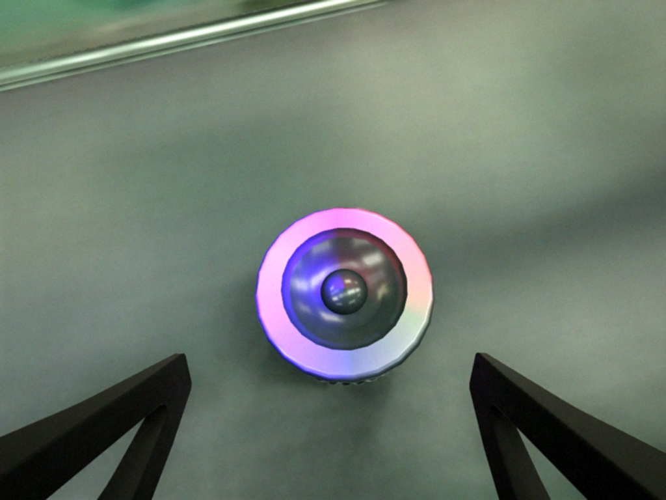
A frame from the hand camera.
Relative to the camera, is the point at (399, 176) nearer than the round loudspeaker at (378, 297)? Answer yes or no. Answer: No
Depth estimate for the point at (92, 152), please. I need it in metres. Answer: 0.212 metres
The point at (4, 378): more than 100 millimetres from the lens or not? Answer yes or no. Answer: Yes
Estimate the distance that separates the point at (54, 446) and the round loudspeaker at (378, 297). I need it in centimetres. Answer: 8.5 centimetres
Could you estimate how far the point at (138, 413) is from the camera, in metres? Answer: 0.083 metres
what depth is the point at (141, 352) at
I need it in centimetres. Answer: 16.6 centimetres
